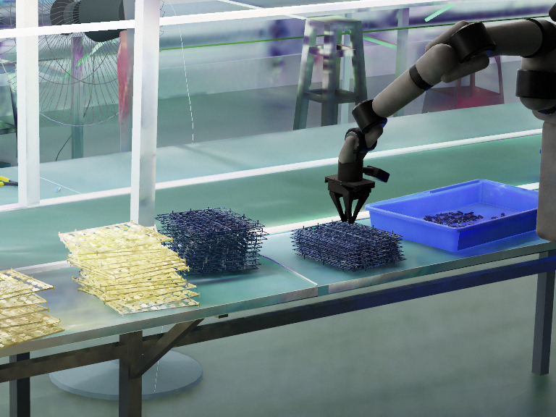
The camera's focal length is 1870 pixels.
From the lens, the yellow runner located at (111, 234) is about 3.92 meters away.
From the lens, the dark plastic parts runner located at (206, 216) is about 4.18 meters away.
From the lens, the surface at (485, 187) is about 4.78 meters away.
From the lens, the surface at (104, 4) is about 5.47 meters away.
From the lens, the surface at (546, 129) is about 4.27 meters away.
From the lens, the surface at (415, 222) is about 4.36 meters away.
